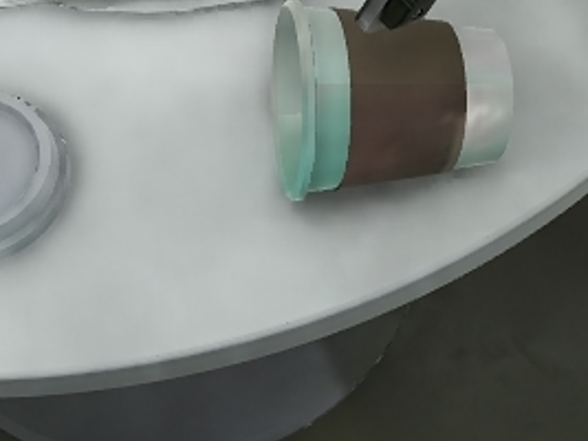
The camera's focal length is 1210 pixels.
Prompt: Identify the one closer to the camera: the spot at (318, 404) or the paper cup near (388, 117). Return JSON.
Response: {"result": "paper cup near (388, 117)"}

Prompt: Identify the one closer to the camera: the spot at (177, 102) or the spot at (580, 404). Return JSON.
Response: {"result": "spot at (177, 102)"}

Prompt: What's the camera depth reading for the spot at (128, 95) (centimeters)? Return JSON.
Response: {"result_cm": 57.7}

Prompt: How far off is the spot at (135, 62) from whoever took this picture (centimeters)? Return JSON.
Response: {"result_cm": 58.6}

